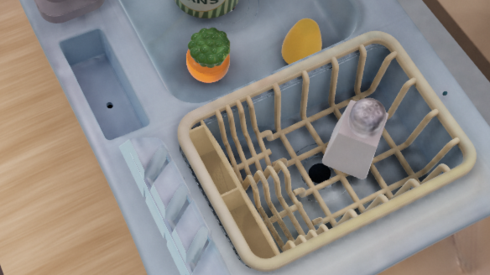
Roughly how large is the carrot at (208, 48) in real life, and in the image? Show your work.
Actual size: about 4.5 cm
Edge pixels: (208, 29), (208, 82)
Apparent size = 82 - 29 = 53 px
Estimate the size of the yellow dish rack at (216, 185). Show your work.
Actual size: about 18.4 cm
Edge pixels: (210, 202), (433, 90)
Apparent size = sqrt((433 - 210)^2 + (202 - 90)^2) = 250 px
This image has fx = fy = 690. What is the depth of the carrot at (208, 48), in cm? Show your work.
Distance from the camera = focal length * actual size / apparent size = 690 * 4.5 / 53 = 58.6 cm
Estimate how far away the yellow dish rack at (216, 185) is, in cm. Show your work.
Distance from the camera = focal length * actual size / apparent size = 690 * 18.4 / 250 = 50.8 cm
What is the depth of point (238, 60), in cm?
58.8
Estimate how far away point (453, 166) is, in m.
0.513
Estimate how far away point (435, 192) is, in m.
0.482
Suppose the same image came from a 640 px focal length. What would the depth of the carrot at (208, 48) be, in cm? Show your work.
Distance from the camera = focal length * actual size / apparent size = 640 * 4.5 / 53 = 54.3 cm
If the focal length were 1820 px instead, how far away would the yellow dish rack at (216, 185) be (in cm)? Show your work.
Distance from the camera = focal length * actual size / apparent size = 1820 * 18.4 / 250 = 134.0 cm
